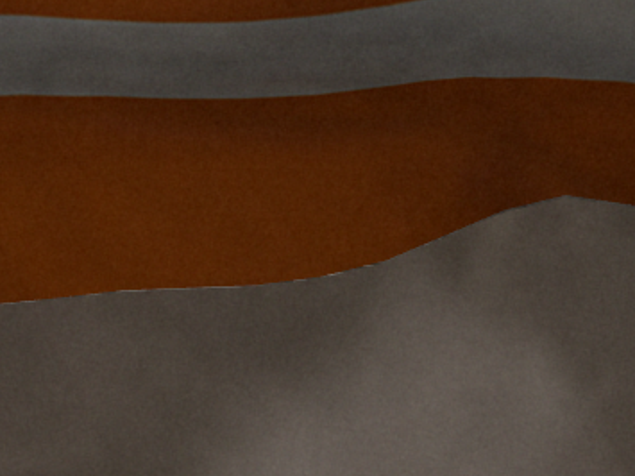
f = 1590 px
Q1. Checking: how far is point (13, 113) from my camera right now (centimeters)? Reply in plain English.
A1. Close to 10.8 centimetres.

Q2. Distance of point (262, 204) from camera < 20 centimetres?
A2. Yes

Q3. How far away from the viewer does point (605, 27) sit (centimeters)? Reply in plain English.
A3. Its depth is about 11.9 centimetres.

